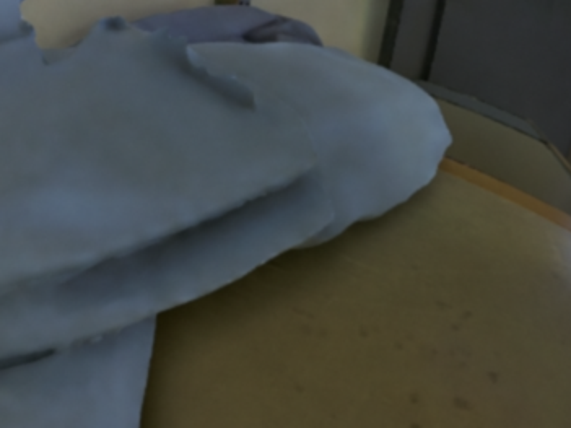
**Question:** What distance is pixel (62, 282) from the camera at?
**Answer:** 2.6 inches

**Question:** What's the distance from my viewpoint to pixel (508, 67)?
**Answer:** 46.9 inches

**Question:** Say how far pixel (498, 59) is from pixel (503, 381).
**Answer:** 58.4 inches

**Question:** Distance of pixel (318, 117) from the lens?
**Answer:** 5.6 inches

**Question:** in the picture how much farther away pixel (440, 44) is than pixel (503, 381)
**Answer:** 47.7 inches

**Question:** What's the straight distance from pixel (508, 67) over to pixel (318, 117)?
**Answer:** 56.8 inches

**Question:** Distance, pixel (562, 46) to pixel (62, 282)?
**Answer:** 62.7 inches

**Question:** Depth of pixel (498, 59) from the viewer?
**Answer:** 47.3 inches

